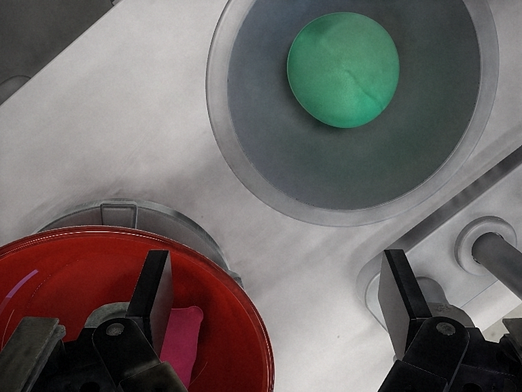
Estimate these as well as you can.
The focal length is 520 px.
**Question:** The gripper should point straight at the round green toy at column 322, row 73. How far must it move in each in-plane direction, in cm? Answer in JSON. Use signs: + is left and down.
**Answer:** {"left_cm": -2.9, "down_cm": -3.8}

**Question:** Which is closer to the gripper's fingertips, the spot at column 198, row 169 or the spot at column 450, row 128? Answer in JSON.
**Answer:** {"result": "spot at column 198, row 169"}

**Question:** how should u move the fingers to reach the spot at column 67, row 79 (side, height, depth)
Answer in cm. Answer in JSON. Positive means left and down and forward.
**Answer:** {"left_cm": 10.3, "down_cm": -4.1, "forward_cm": 10.1}

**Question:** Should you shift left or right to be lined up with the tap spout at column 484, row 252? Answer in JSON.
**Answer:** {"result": "right"}

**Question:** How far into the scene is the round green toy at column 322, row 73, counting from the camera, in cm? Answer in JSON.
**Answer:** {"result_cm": 28.9}

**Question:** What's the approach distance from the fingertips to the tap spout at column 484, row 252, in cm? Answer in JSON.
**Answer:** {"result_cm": 8.9}

